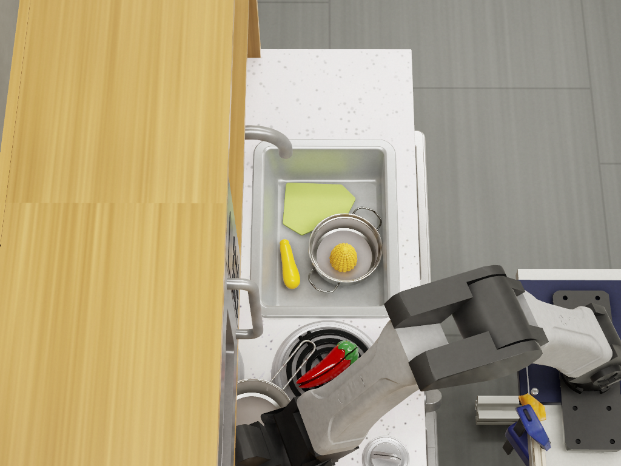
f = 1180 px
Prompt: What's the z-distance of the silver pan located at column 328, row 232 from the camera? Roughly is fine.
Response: Around 158 cm

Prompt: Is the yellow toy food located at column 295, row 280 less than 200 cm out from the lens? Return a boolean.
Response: True

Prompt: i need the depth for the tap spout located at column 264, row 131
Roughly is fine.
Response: Around 138 cm

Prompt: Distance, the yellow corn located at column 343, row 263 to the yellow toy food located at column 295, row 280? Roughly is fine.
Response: Around 7 cm

